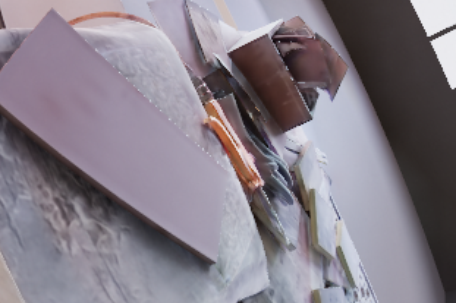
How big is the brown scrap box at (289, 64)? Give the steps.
Actual size ≈ 17.5 cm
Edge pixels: (262, 27), (316, 100)
Size in the image = √((316 - 262)² + (100 - 27)²) = 91 px
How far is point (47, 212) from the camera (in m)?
0.27
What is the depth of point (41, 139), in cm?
28.4
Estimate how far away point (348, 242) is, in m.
0.84
